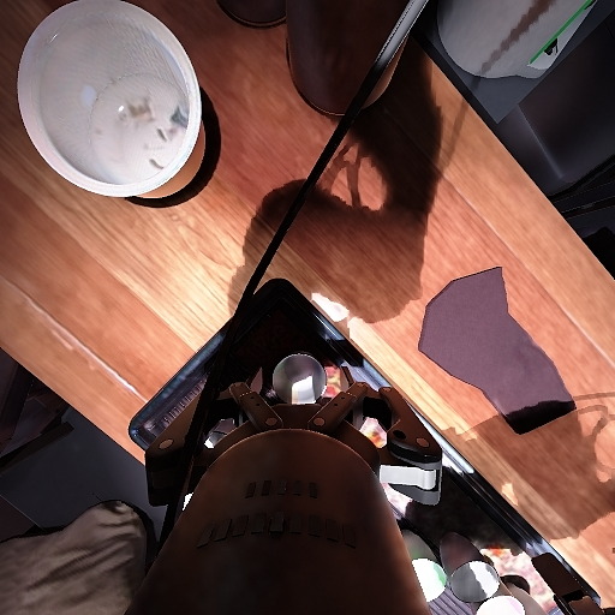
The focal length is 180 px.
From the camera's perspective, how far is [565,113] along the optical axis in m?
0.431

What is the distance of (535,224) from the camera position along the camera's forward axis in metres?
0.248

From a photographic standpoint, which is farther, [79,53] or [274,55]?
[274,55]

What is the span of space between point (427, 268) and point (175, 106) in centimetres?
37.8

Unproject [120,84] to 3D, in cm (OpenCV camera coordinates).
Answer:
(-21.4, -25.5, 20.7)

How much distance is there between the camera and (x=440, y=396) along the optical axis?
0.884 feet

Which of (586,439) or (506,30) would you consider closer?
(506,30)

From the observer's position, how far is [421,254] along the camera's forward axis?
25.1cm

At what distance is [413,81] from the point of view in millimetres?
232

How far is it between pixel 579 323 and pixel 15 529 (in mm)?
1667

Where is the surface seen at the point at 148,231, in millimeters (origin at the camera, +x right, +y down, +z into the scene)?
(-216, -104, 246)

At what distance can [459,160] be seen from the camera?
0.789 feet

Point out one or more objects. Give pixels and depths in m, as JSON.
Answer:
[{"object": "round bowl", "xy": [87, 67], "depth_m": 0.189}, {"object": "dark cloth", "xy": [481, 356], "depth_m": 0.259}, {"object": "small white tea cup", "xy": [464, 569], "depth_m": 0.224}]

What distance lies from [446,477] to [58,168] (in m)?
0.547

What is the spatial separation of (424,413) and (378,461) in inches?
9.88

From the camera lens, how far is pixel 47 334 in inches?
10.12

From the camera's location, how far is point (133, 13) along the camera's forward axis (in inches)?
6.51

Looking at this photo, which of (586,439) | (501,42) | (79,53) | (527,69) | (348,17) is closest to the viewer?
(348,17)
